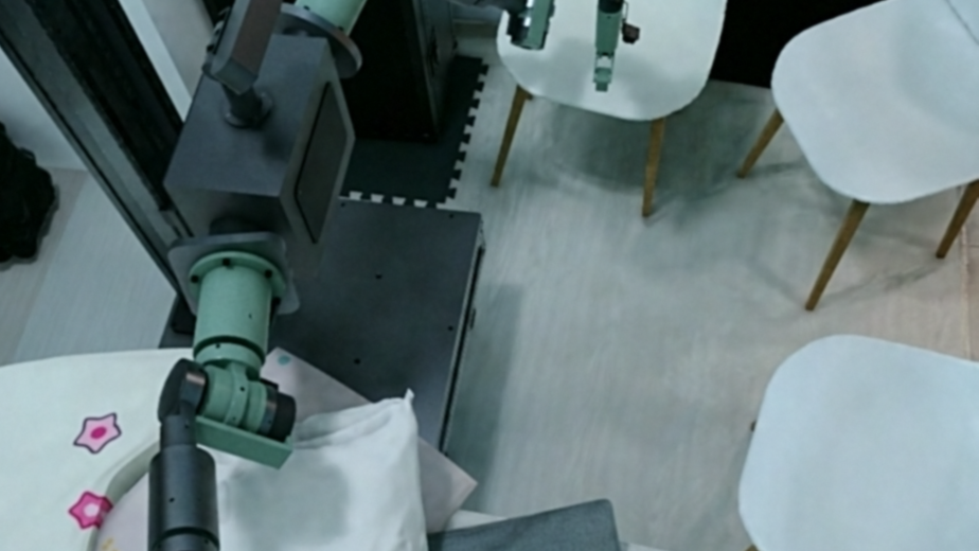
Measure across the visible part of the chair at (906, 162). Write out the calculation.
Real size ≈ 57.6 cm
Edges: (836, 18), (949, 248)
Size in the image = √((949 − 836)² + (248 − 18)²) = 256 px
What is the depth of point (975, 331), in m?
2.126
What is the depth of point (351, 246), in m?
1.943
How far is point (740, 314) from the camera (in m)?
2.190
